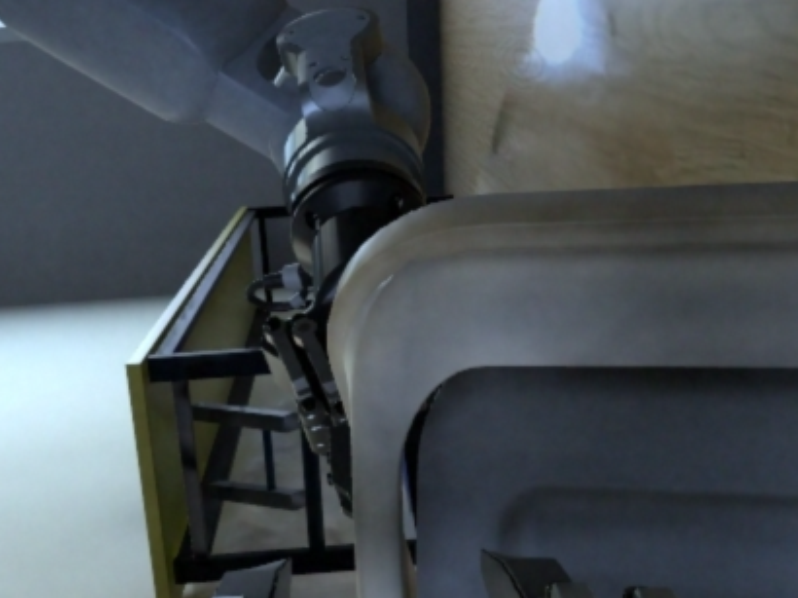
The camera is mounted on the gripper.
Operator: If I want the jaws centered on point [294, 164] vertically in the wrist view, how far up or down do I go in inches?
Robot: 5.1 up
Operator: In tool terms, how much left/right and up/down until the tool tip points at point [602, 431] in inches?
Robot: 2.3 to the right; 1.2 up
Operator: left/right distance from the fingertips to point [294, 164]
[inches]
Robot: 1.4 to the left
